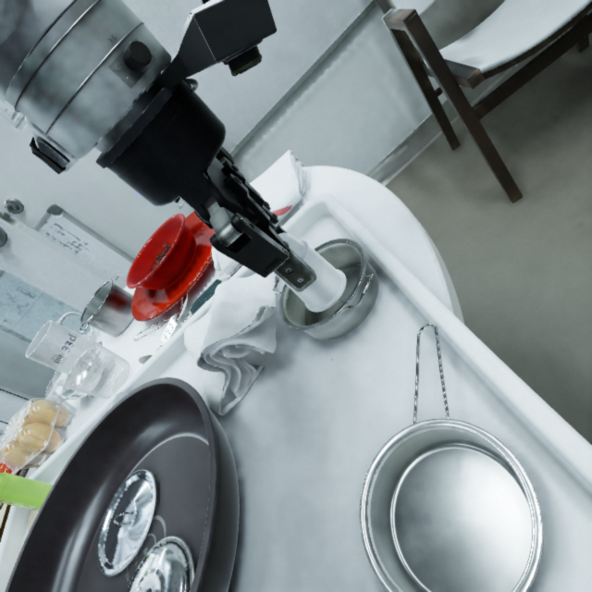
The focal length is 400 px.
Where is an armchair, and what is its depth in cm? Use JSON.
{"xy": [517, 26], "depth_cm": 107.0}
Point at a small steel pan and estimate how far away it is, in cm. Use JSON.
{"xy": [442, 501], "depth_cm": 23.7}
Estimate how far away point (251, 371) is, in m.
0.418
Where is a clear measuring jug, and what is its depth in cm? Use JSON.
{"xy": [83, 372], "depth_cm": 58.8}
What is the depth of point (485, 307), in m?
1.128
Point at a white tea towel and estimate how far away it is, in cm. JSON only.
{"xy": [241, 327], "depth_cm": 38.8}
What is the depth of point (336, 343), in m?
0.368
